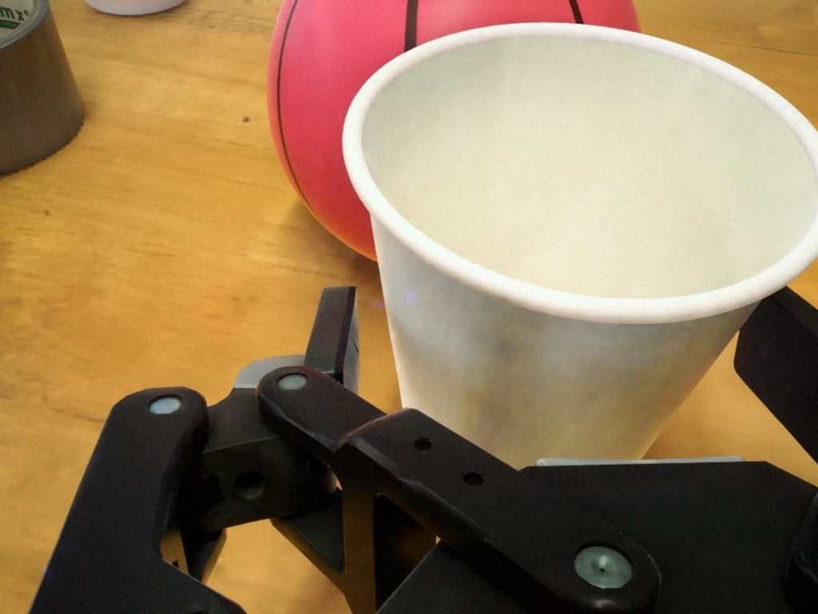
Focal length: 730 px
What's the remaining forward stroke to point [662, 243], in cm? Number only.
1.3
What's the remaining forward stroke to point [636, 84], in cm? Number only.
1.5
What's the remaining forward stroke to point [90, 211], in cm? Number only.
11.8
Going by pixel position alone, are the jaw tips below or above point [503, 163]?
below
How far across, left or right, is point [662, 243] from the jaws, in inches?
right by 1.2
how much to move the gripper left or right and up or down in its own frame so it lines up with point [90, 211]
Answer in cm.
left by 15.2, down by 1.8
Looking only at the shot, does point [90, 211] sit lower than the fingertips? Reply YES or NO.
NO
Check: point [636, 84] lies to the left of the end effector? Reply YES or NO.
NO
